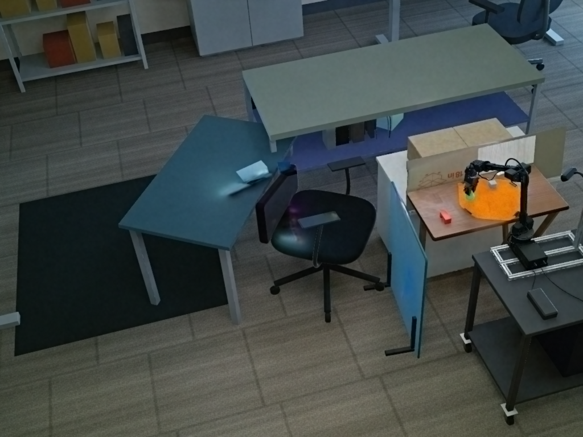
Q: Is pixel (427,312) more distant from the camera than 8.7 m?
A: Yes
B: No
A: B
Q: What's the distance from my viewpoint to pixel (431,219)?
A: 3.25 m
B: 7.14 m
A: A
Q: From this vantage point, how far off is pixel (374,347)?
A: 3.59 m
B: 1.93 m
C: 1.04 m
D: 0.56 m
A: A
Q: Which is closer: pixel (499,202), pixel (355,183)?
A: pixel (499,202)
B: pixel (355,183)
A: A
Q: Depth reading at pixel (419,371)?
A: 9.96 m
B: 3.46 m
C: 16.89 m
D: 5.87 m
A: B
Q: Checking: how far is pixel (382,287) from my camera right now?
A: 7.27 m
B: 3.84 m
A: B
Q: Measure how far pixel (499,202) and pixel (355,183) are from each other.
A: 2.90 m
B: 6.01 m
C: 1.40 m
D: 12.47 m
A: C
